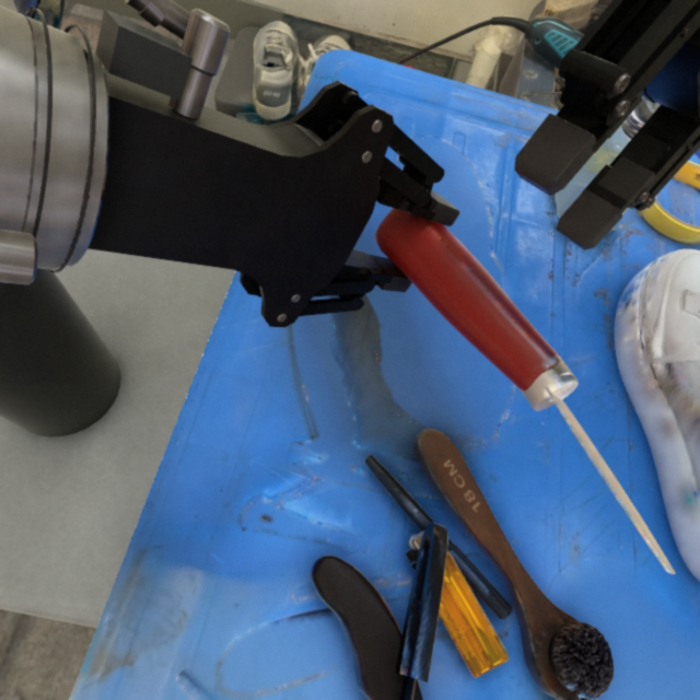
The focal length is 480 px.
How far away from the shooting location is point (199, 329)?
64.2 cm

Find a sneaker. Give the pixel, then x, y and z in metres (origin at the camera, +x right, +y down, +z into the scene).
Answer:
[275,90], at (-0.161, -0.558, 1.039)

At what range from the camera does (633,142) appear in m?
0.20

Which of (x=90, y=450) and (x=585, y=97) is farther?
(x=90, y=450)

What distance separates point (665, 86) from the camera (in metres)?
0.17

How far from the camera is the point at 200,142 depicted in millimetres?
132

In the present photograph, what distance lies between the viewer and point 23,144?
0.314 ft

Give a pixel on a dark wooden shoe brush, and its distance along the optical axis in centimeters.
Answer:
(584, 669), 26.5 centimeters

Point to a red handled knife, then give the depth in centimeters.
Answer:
(413, 253), 20.9 centimeters

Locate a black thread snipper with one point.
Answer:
[416, 649]

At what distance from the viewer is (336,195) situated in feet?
0.55

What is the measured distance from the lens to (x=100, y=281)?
2.132 feet

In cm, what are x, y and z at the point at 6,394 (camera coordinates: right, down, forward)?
(-30.8, 4.0, 43.3)

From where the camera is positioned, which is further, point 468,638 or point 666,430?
point 666,430

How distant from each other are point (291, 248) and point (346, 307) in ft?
0.17

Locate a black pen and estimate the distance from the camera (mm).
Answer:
(491, 603), 291 mm

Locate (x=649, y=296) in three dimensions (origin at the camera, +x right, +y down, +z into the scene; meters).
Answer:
(0.232, -0.041, 0.374)

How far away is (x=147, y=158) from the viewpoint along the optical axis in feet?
0.42

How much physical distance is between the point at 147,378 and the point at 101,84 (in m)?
0.54

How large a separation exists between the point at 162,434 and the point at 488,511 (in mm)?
414

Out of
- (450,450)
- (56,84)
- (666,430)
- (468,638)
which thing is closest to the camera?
(56,84)
